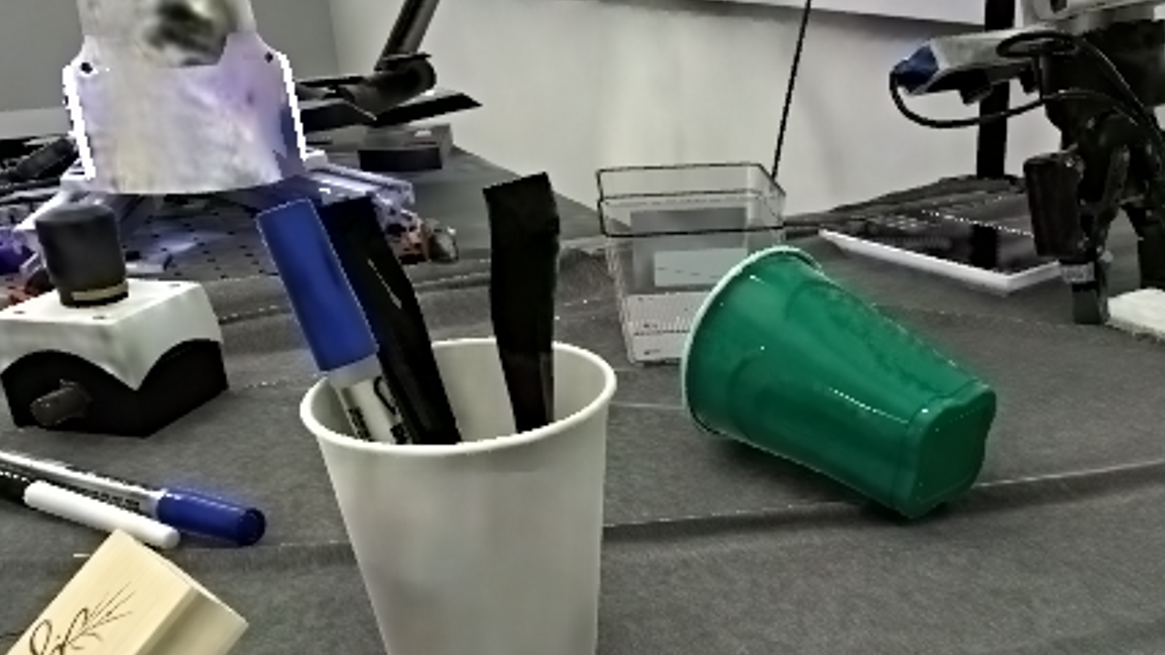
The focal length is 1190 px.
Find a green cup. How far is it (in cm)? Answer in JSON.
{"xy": [748, 375], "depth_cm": 51.8}
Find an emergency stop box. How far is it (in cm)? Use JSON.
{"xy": [110, 356], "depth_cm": 57.7}
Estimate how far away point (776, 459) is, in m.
0.567
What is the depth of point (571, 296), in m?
0.807
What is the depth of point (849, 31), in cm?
133.5
